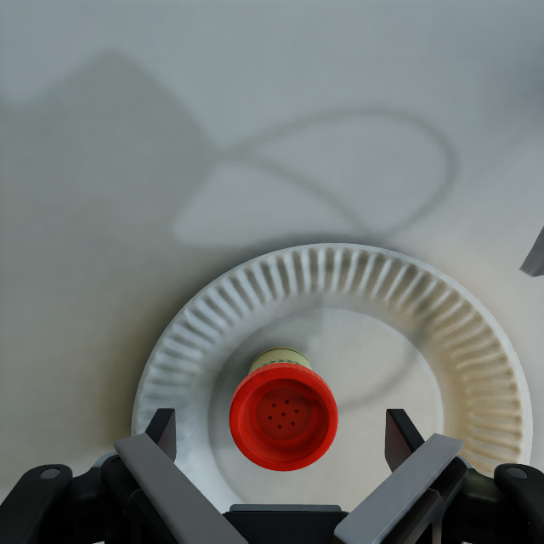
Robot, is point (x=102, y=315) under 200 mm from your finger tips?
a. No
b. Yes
b

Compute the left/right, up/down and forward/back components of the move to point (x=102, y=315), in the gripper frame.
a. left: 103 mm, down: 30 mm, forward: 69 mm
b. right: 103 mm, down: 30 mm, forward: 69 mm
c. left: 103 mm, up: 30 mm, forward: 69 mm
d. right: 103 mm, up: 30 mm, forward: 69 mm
c

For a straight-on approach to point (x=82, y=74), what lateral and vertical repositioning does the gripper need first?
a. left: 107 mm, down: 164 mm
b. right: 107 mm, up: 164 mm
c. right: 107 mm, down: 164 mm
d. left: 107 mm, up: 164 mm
d

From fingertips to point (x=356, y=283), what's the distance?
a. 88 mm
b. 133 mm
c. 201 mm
a

